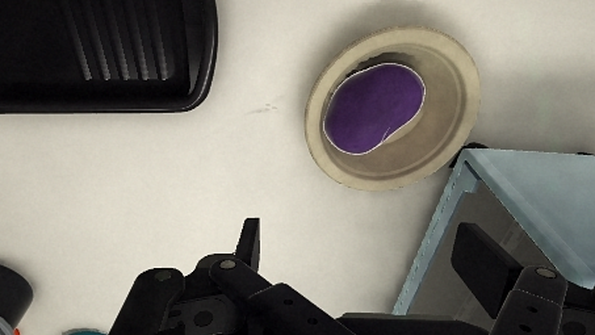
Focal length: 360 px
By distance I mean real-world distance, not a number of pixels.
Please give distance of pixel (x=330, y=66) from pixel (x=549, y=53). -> ~8.3 inches
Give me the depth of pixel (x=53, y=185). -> ~15.4 inches
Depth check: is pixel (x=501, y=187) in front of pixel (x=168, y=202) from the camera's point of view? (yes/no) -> Yes
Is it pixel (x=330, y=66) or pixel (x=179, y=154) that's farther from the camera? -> Pixel (x=179, y=154)
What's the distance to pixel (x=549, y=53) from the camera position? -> ~13.9 inches
